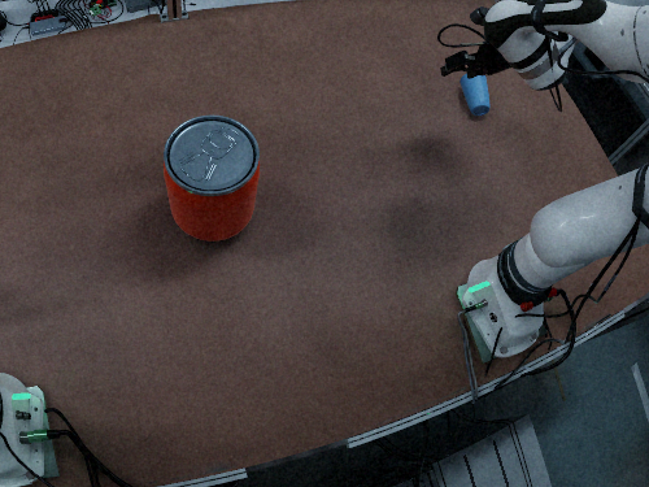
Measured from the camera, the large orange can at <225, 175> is 759 mm away.
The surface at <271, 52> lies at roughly 1175 mm from the camera.
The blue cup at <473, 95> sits 1188 mm from the camera.
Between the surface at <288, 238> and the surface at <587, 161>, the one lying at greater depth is the surface at <587, 161>.
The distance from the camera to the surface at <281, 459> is 809 mm.
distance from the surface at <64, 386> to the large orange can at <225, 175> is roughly 500 mm
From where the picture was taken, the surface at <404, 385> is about 885 mm away.
